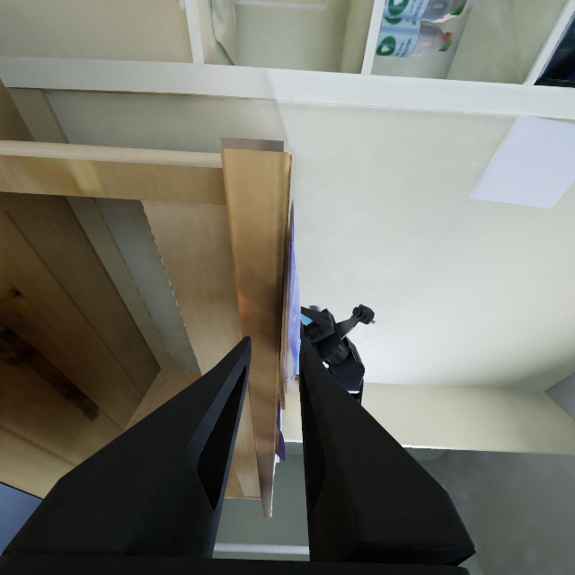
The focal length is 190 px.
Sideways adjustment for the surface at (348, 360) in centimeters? 12.2 to the right
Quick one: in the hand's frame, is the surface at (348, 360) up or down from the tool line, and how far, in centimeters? 22.1 down
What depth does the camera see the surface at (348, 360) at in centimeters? 37.2
